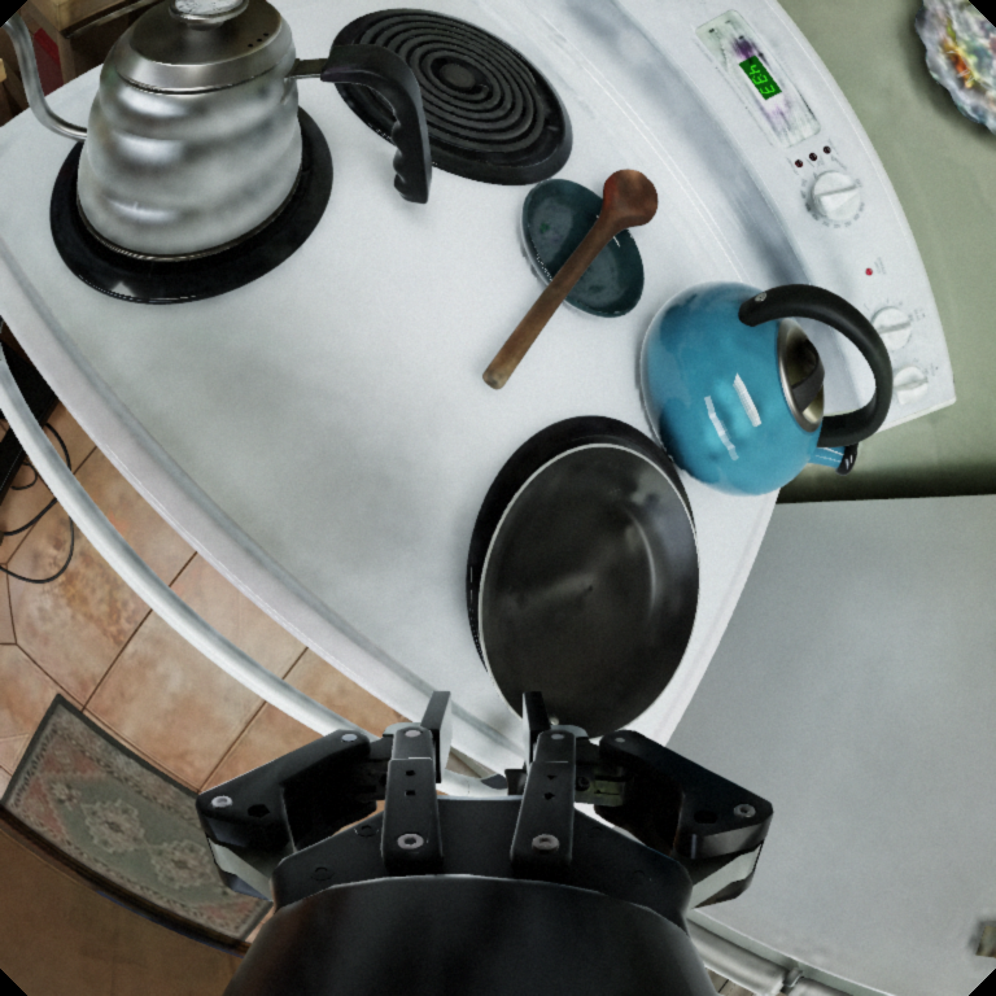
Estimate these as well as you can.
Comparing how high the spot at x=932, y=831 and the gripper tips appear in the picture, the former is lower.
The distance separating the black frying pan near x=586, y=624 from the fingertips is 171 millimetres.
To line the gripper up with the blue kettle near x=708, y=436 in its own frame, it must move 136 millimetres up.
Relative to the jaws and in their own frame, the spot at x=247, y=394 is 133 millimetres left, 144 millimetres up and 53 millimetres forward.
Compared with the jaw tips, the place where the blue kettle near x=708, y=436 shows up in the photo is higher.
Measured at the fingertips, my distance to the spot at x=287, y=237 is 277 millimetres.
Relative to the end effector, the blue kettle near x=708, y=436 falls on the right.
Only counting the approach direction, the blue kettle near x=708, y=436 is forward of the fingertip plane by 156 millimetres.
